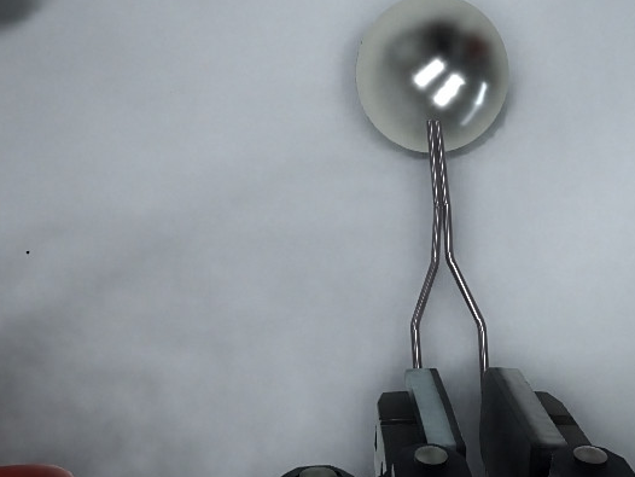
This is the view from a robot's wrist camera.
Question: Tell me if the small steel ladle at <438, 45> is beyond 40cm from the camera. Write 1 for yes and 0 for no.
Answer: 0

Question: How far does point <100, 30> lie from the point of view of this shot, in cm? Tell me briefly.
Answer: Maybe 20.3cm.

Question: what's the real distance point <425, 57> to the small steel ladle at <438, 45>
[cm] Tell me briefly.
Answer: roughly 0.4cm

Question: Tell me the distance between the camera and point <133, 296>. [cm] Tell me briefly.
Answer: It's about 18.0cm away.

Question: What's the camera depth reading for point <188, 1>, in cm? Tell me briefly.
Answer: Around 20.6cm.

